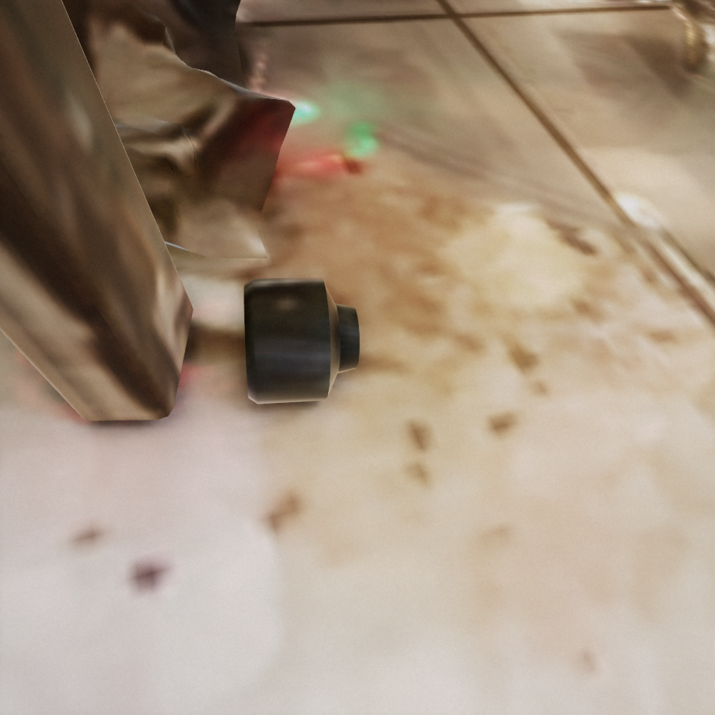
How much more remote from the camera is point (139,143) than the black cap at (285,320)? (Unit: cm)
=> 4.0 cm
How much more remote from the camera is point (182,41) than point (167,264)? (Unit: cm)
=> 8.6 cm
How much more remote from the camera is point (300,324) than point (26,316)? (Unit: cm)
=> 2.8 cm
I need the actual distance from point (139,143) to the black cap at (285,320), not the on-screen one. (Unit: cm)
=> 8.4 cm
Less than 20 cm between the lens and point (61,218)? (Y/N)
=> Y
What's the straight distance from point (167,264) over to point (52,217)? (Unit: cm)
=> 4.7 cm
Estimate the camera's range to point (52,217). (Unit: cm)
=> 8.1 cm
